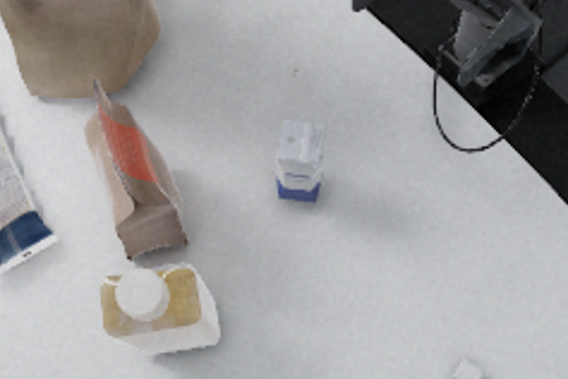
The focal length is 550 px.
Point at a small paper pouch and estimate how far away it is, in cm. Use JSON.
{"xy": [125, 164], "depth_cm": 49.0}
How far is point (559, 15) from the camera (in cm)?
76.3
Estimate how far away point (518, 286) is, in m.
0.53
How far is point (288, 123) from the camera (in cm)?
53.5
